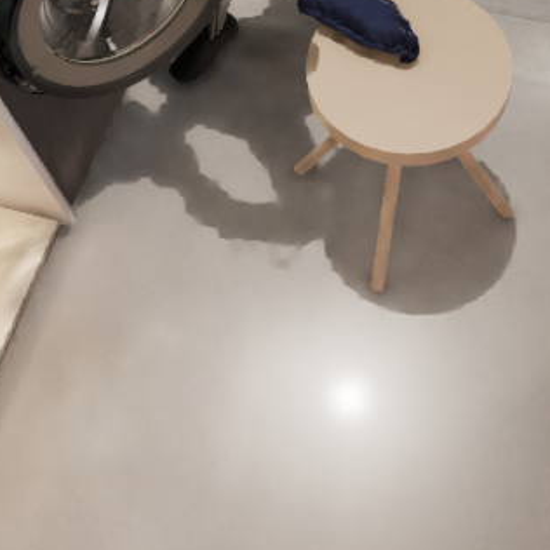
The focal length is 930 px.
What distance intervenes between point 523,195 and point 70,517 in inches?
42.10

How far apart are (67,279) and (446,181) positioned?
0.806m

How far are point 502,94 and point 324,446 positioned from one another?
2.344 ft

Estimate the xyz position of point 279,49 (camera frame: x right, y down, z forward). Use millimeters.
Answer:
(10, -518, 2081)

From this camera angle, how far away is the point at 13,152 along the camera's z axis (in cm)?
167.0

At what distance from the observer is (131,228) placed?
6.372 feet

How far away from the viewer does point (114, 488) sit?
1.746 metres

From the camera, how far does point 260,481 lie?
172.5cm

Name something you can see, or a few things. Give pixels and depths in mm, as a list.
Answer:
- stool (453, 60): 1487 mm
- dark blue clothes (348, 7): 1480 mm

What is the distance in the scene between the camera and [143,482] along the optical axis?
174.4 centimetres

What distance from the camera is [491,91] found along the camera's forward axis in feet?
4.782

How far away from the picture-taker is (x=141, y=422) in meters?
1.787

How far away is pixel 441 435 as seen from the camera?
172.4 cm

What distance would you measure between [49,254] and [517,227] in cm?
96.1

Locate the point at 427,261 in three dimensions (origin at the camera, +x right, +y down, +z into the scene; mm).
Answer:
(304, -29, 1853)
